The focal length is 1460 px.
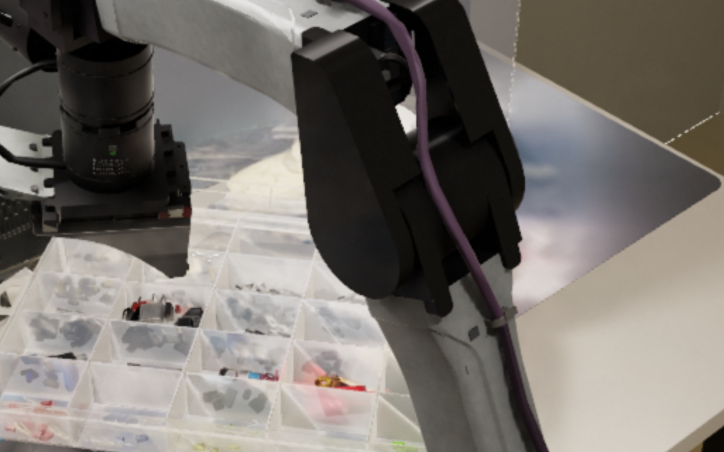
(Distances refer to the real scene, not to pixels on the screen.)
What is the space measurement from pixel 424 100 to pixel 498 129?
1.97 inches

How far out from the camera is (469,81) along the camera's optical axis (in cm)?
70.1

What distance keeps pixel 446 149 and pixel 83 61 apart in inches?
10.15

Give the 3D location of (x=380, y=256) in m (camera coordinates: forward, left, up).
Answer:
(0.683, -0.009, -0.014)

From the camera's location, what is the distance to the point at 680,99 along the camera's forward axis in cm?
277.0

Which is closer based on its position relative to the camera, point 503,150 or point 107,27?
point 503,150

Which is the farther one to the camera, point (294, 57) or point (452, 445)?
point (452, 445)

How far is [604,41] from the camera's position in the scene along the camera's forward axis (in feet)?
8.206

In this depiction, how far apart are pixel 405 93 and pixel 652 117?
207.6 cm

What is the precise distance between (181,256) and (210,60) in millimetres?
265

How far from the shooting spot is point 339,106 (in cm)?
65.4

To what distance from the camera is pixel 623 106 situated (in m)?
2.640

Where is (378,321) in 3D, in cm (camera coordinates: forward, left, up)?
(73.5, -0.9, -4.8)

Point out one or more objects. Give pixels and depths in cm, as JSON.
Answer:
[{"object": "switches", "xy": [165, 312], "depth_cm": 104.4}]

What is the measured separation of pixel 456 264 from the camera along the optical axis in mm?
723

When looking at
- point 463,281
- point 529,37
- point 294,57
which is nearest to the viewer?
point 294,57

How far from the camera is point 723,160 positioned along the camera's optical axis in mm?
2763

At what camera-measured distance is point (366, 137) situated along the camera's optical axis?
26.06 inches
